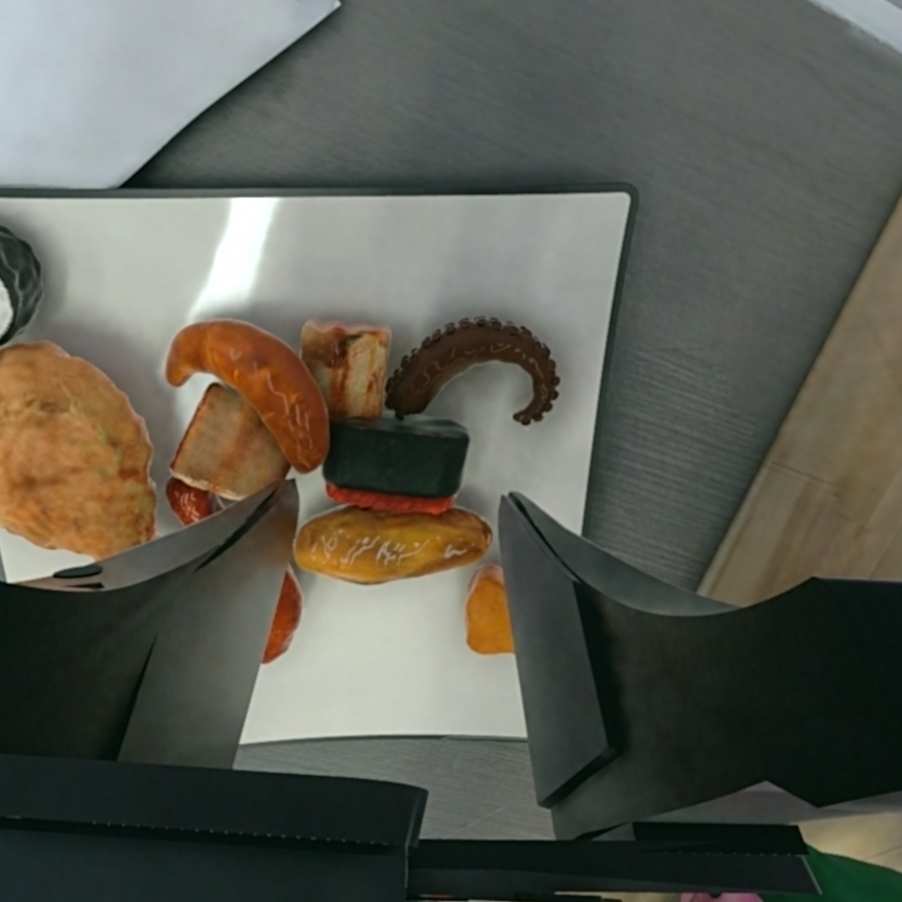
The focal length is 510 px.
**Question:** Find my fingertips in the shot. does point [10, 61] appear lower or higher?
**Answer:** Higher.

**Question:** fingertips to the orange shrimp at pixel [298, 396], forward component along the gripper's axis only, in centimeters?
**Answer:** About 2.1 centimeters.

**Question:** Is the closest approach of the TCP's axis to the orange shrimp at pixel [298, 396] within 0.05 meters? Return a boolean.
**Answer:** True

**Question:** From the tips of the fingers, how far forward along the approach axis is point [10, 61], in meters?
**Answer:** About 0.079 meters.

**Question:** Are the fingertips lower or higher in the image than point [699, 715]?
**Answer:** Higher.

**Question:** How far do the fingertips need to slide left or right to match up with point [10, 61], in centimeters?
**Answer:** Left 11.0 centimeters.

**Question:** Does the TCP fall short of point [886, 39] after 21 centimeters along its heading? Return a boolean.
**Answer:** False

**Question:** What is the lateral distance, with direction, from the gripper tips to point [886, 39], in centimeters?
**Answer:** Right 17.8 centimeters.

